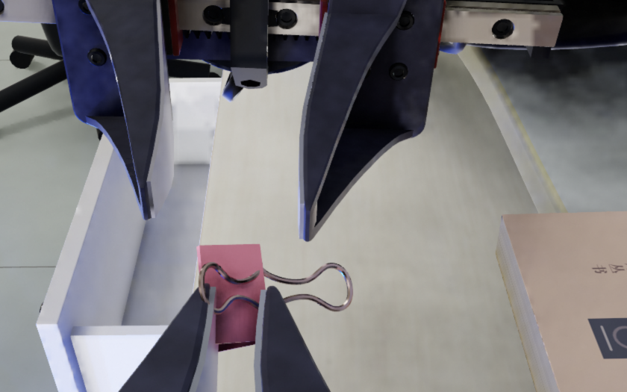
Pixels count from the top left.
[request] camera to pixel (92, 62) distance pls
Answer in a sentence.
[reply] From the lens, pixel (92, 62) is about 8.3 inches away.
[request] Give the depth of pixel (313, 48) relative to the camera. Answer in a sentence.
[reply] The range from the camera to pixel (313, 48) is 9.0 inches.
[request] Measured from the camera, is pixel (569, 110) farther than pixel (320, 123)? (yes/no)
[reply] yes
